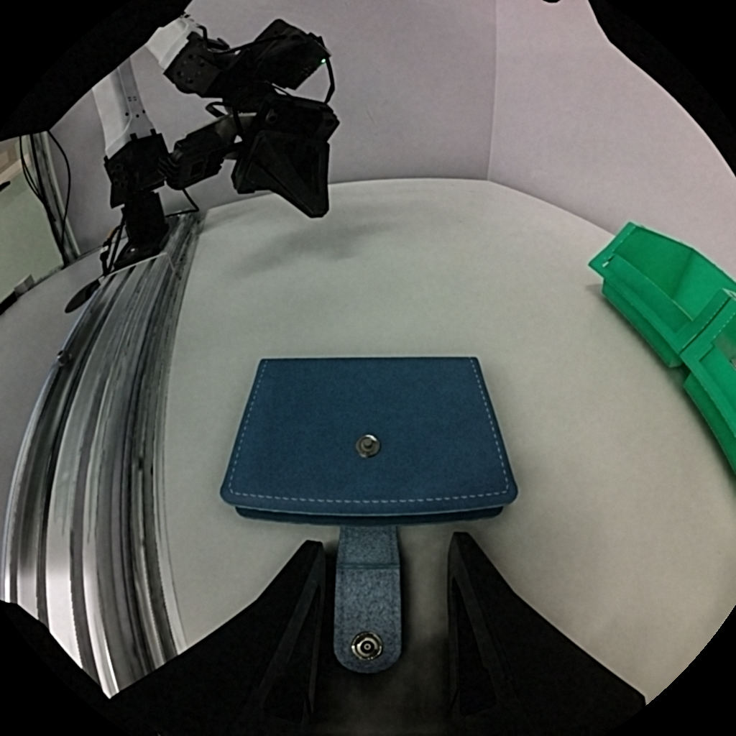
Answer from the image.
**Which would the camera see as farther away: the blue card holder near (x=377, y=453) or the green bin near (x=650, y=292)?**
The green bin

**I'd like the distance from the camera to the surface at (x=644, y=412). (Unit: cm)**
~12.9 centimeters

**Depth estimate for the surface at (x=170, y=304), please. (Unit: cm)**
~24.8 centimeters

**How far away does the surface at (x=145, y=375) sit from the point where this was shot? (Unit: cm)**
~16.9 centimeters

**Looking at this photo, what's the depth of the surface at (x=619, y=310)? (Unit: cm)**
~20.3 centimeters

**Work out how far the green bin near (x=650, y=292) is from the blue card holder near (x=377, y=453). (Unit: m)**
~0.239 meters

